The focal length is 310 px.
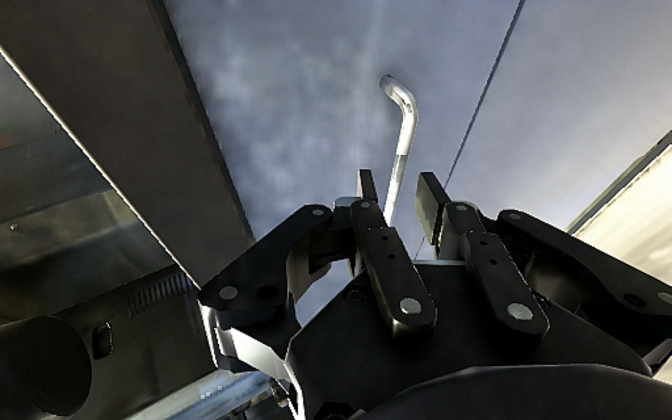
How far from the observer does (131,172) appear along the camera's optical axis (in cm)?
11.5

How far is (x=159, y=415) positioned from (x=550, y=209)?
0.80 metres

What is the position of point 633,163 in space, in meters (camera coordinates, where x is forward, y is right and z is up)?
(0.584, 0.556, 0.087)

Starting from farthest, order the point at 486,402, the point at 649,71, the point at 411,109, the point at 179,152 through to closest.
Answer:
1. the point at 649,71
2. the point at 411,109
3. the point at 179,152
4. the point at 486,402

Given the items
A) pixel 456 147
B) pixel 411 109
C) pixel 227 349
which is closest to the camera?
pixel 227 349

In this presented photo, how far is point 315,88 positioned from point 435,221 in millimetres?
80

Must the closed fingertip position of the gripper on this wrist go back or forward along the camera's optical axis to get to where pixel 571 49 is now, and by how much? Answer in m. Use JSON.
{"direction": "forward", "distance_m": 0.045}

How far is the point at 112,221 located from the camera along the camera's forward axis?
0.45 m

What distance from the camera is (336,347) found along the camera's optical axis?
0.07 meters

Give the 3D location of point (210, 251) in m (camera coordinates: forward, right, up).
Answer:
(0.168, -0.067, -0.022)

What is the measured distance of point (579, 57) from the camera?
0.744 feet

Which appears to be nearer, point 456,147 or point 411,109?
point 411,109

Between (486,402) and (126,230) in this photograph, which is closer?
(486,402)

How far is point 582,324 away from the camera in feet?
0.26

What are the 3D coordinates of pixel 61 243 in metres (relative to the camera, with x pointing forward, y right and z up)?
(0.431, -0.380, -0.046)

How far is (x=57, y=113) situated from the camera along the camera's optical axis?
0.09 metres

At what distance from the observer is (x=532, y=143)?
0.979ft

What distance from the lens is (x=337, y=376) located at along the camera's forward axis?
0.214ft

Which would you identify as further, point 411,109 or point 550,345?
point 411,109

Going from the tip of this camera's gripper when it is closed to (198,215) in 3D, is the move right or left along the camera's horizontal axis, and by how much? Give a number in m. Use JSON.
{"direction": "left", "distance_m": 0.095}

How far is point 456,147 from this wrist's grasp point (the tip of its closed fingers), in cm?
9.7

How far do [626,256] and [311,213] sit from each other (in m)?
1.00

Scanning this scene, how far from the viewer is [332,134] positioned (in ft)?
0.55

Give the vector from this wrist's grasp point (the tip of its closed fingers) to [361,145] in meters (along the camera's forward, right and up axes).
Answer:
(0.014, -0.015, 0.026)

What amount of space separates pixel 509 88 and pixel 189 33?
7.99 inches

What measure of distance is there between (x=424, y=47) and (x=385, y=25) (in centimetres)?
2.9

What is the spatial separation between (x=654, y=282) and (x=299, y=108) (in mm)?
139
